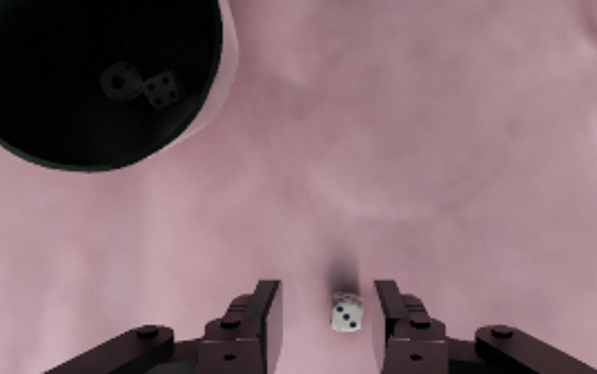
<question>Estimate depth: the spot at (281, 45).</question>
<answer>Around 22.7 centimetres.</answer>
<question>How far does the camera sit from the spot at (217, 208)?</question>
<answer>Around 23.5 centimetres.</answer>
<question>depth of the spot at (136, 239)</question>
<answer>Around 23.7 centimetres.</answer>
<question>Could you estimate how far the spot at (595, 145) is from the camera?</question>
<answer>Around 22.4 centimetres.</answer>
